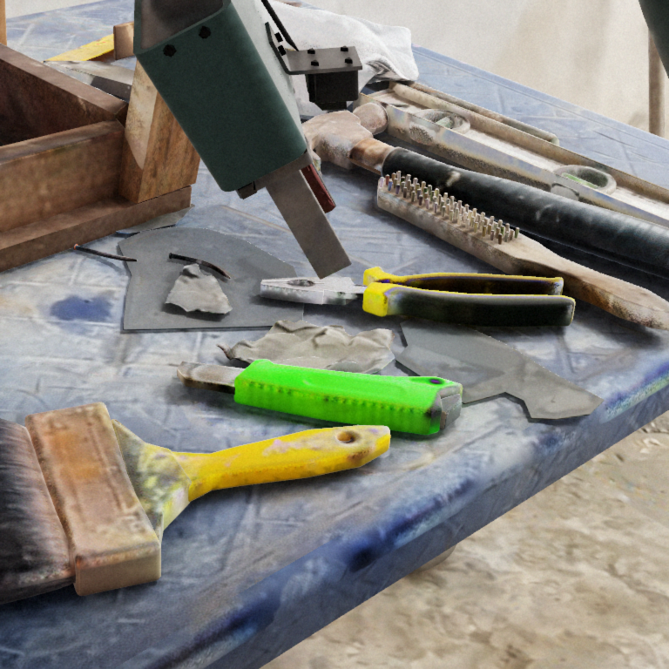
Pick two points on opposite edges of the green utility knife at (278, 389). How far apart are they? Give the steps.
Actual size ~ 15.3 cm
Edge pixels: (179, 379), (460, 408)
Size in pixels = sqrt((460 - 179)**2 + (408 - 379)**2) = 282 px
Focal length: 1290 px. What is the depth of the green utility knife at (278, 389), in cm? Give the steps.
Distance = focal length * actual size / size in pixels = 1290 * 15.3 / 282 = 70.0 cm
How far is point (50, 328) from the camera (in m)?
0.76
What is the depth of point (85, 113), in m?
0.90
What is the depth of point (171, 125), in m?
0.85
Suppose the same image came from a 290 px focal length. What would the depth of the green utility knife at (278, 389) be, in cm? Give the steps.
Distance = focal length * actual size / size in pixels = 290 * 15.3 / 282 = 15.7 cm
